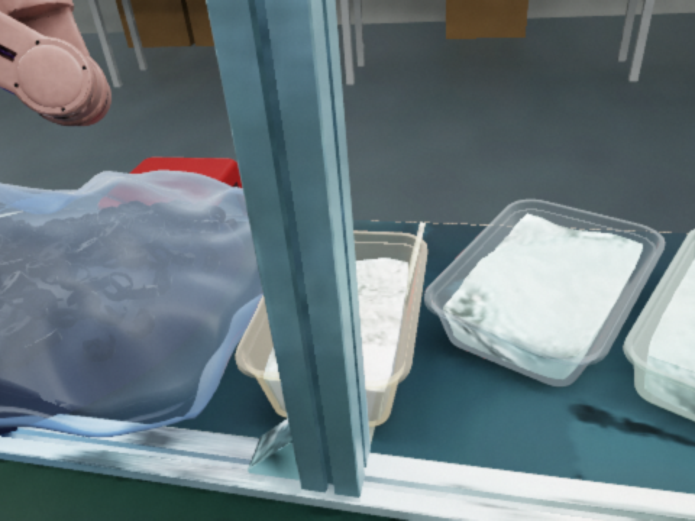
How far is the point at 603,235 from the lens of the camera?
1.827ft

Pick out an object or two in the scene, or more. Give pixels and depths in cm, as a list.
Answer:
- metal post (316,311): 29.7 cm
- clear plastic tub (501,350): 46.1 cm

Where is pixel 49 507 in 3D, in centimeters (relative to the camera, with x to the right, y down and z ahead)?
(-20.9, 17.3, 40.9)

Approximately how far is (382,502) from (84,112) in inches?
16.85

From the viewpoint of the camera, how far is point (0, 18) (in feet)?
1.583

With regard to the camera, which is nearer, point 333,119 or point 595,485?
point 333,119

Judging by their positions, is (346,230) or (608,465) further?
(608,465)

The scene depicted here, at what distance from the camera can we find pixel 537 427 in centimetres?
42.9

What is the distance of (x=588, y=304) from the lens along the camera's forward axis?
483mm

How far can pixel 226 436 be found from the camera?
43.7 cm

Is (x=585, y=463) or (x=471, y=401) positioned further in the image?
(x=471, y=401)

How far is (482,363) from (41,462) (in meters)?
0.350

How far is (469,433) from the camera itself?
429 mm

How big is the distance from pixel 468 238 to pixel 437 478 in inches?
12.03

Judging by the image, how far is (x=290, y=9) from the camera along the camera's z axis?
21.4 cm

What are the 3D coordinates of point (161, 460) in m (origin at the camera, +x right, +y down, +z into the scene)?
(-0.135, 0.145, 0.422)

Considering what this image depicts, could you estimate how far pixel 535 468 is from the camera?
0.402 m

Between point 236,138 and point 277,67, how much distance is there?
3.7 centimetres
